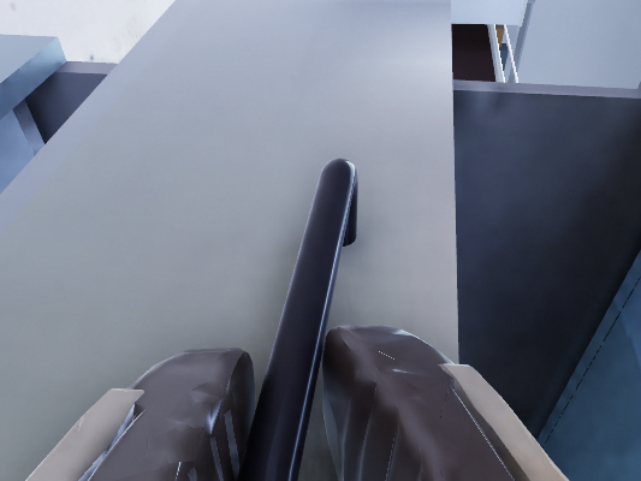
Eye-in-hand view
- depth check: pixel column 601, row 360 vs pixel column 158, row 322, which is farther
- pixel column 601, row 360
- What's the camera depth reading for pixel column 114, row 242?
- 14.1 centimeters
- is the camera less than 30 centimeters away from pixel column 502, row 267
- no
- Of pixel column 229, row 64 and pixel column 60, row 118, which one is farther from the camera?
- pixel column 60, row 118
